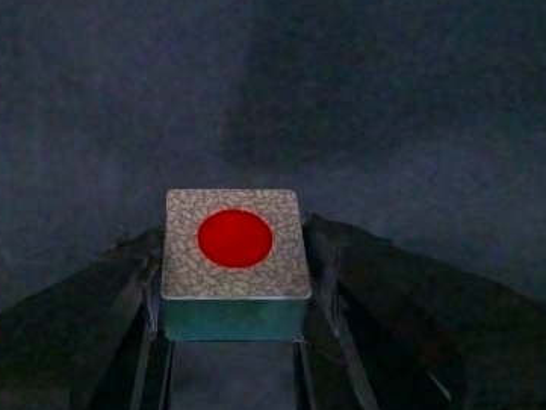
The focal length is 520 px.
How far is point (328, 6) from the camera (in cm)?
13.6
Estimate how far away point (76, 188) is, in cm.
18.8
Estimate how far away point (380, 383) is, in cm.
10.9
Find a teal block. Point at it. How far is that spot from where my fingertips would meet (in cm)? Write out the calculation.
Where the fingertips would meet: at (231, 230), depth ~ 14.8 cm
Teal block: at (212, 276), depth ~ 12.9 cm
Forward = object depth - fingertip depth = 12.9 - 14.8 = -1.9 cm
Right of the fingertips ~ -0.5 cm
Down from the fingertips ~ 1.1 cm
Straight-line distance = sqrt(forward**2 + right**2 + down**2) = sqrt((-1.9)**2 + (-0.5)**2 + 1.1**2) = 2.3 cm
